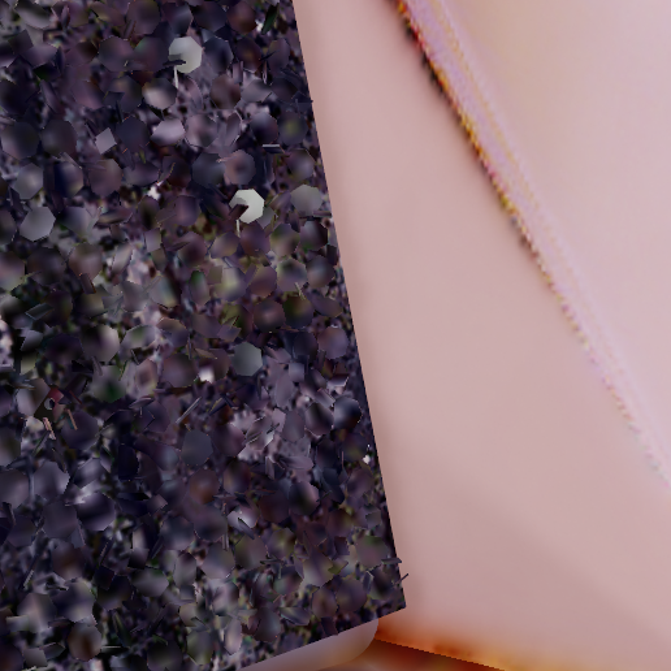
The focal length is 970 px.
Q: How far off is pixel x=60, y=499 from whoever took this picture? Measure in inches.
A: Approximately 9.6in.
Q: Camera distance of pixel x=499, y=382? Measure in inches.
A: Approximately 10.6in.
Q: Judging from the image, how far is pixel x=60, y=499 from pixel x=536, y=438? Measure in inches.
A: Approximately 5.0in.
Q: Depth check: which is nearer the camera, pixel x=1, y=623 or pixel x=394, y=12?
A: Pixel x=1, y=623.
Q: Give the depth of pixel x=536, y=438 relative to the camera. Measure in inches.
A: Approximately 10.4in.
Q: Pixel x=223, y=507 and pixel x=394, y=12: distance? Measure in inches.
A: Approximately 5.7in.
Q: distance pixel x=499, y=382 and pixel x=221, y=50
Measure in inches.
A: Approximately 4.7in.
